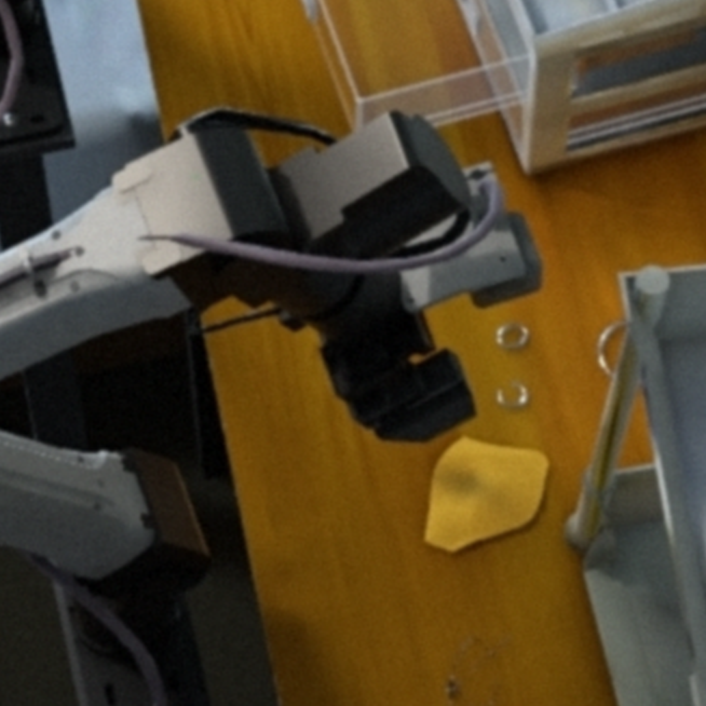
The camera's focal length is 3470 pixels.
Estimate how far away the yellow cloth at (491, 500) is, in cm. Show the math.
True size ≈ 6.8 cm
Edges: (431, 488), (537, 509)
Apparent size = √((537 − 431)² + (509 − 488)²) = 108 px
Distance = focal length × true size / apparent size = 3470 × 6.8 / 108 = 218.5 cm
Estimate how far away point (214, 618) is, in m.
2.995
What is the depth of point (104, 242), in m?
1.782
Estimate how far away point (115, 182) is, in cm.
179.2
